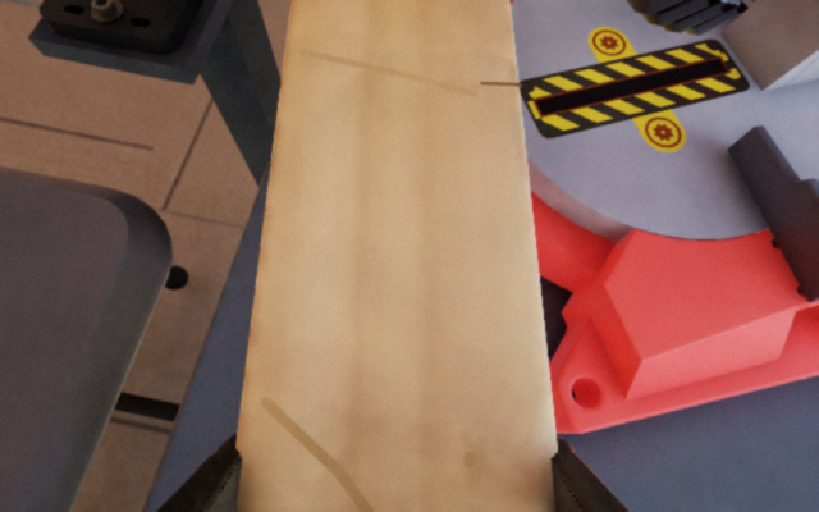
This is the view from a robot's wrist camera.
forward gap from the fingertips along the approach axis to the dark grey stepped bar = 10.4 cm
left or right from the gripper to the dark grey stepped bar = right
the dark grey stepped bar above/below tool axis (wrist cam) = 3.1 cm up
